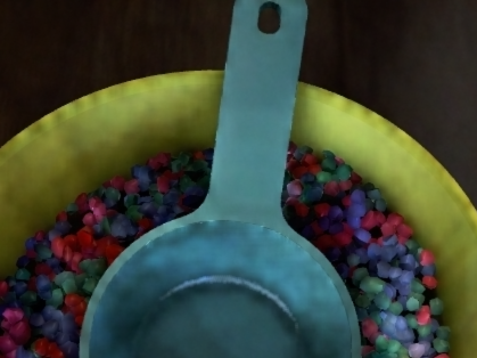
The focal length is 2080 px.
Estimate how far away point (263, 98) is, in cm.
62.6
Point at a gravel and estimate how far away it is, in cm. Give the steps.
Location: (364, 293)
Edge pixels: (335, 205), (394, 280)
Apparent size = sqrt((394 - 335)^2 + (280 - 205)^2) = 95 px
Actual size ≈ 2.9 cm
Depth = focal length * actual size / apparent size = 2080 * 2.9 / 95 = 63.5 cm
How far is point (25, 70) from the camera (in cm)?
71.0
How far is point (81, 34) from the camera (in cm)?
71.6
